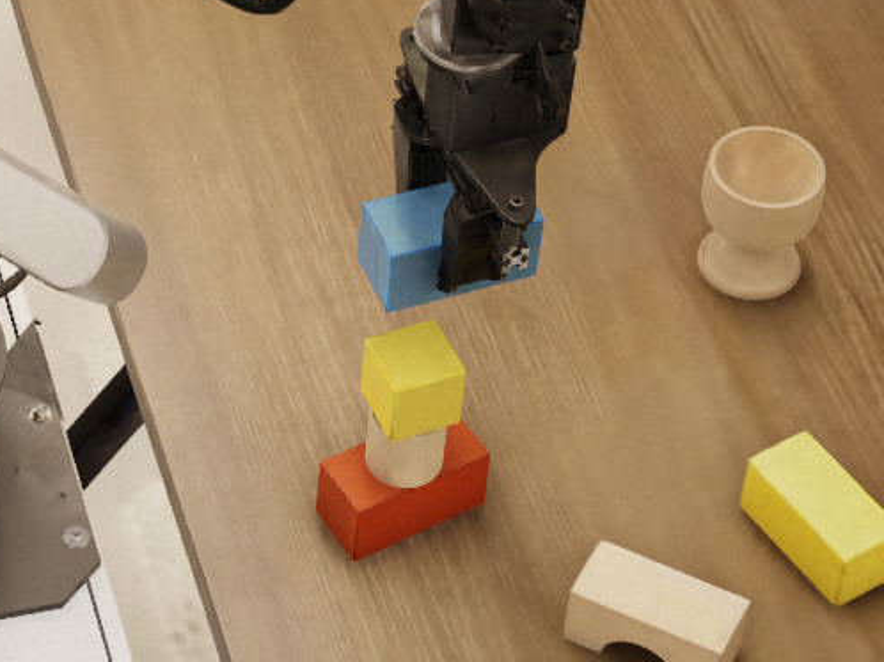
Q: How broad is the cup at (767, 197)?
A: 0.05 m
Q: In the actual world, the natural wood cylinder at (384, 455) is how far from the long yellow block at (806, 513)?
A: 0.16 m
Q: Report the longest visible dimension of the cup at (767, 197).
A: 0.07 m
